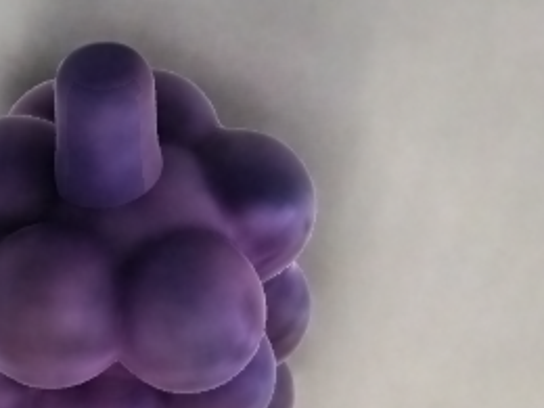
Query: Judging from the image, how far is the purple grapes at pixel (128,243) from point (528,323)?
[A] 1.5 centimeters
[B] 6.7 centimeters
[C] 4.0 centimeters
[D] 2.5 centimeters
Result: B
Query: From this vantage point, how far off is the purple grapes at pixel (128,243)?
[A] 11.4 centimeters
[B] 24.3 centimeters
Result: A
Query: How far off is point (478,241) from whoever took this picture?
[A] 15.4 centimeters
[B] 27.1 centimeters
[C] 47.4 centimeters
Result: A
